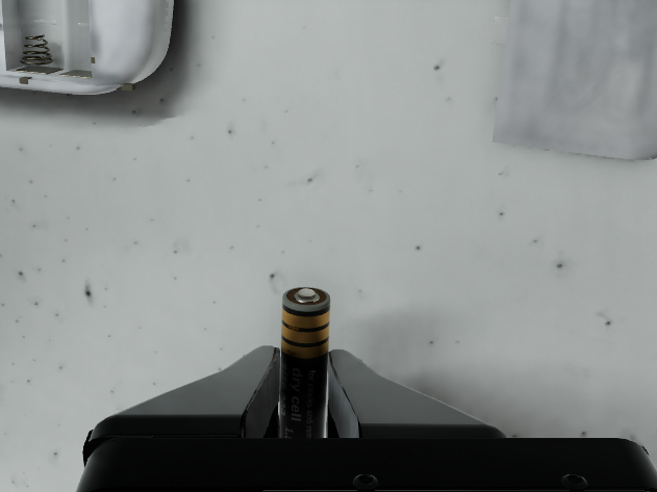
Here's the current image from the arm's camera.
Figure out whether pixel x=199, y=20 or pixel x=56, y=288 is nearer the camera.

pixel x=199, y=20

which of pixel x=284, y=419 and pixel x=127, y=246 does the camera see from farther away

pixel x=127, y=246

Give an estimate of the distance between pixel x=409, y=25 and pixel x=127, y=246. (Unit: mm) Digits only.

90

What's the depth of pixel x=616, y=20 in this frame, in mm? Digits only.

181

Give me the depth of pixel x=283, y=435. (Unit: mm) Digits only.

195

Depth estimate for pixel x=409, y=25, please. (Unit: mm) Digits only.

194

